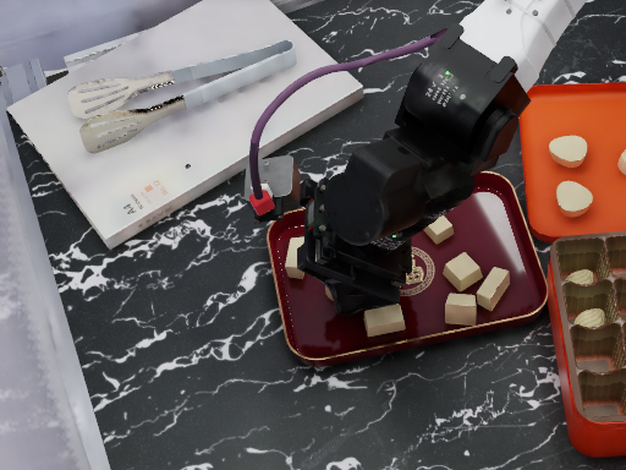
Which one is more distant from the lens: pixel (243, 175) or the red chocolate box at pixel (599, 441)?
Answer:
pixel (243, 175)
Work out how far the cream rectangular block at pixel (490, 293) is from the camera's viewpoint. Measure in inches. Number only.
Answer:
42.4
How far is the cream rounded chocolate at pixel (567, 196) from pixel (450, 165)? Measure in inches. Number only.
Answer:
10.1
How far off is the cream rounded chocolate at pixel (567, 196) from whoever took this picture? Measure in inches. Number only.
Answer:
44.7
